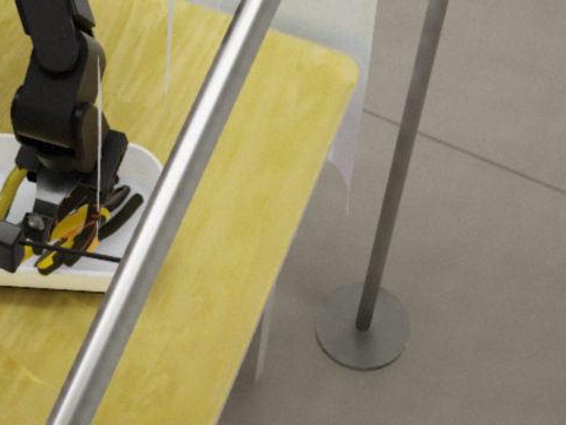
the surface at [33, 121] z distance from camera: 2.0 meters
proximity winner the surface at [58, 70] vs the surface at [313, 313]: the surface at [58, 70]
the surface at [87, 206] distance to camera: 2.2 meters
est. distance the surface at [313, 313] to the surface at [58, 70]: 1.1 meters
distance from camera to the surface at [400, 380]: 3.0 meters
